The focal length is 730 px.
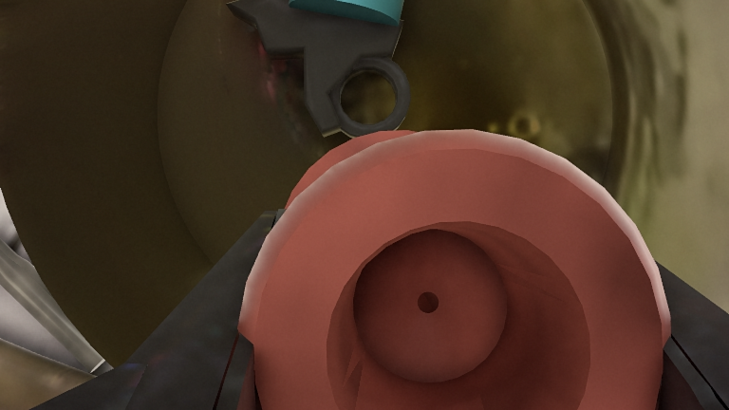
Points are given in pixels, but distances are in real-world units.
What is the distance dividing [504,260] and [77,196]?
0.133m

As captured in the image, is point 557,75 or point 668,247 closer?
point 668,247

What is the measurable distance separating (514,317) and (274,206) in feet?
0.552

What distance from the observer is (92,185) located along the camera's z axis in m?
0.177

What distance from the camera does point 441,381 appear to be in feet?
0.218

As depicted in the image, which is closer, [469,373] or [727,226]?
[469,373]

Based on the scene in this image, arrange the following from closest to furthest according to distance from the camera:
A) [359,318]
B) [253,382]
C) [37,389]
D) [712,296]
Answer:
[253,382] → [359,318] → [712,296] → [37,389]

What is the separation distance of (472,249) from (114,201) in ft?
0.460

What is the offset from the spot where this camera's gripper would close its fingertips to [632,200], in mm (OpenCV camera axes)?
(68, -4, 129)

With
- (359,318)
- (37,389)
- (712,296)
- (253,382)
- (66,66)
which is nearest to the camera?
(253,382)

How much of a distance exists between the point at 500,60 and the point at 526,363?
181 mm

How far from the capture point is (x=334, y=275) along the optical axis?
4.6 centimetres

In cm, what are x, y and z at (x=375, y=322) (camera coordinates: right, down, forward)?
(0.1, 1.1, 6.7)

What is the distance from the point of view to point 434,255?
6.7cm

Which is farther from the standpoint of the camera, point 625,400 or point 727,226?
point 727,226

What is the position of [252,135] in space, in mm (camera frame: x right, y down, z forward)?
(-35, -22, 226)

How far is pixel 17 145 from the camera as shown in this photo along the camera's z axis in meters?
0.150

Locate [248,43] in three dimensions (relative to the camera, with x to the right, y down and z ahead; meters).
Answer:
(-0.036, -0.050, 0.226)

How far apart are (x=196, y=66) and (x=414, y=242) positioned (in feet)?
0.576

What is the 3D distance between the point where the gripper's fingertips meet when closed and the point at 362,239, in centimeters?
2.8

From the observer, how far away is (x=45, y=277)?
0.473ft

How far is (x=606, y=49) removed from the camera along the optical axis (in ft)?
0.731

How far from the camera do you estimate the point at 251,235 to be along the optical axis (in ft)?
0.207

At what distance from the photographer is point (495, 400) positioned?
57mm

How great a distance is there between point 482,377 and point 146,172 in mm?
167

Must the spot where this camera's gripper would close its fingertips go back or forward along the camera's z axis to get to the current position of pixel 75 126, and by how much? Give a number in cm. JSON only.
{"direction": "forward", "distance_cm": 10.2}

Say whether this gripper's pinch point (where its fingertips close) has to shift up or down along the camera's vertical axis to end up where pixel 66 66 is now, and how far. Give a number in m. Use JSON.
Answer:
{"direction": "up", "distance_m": 0.035}
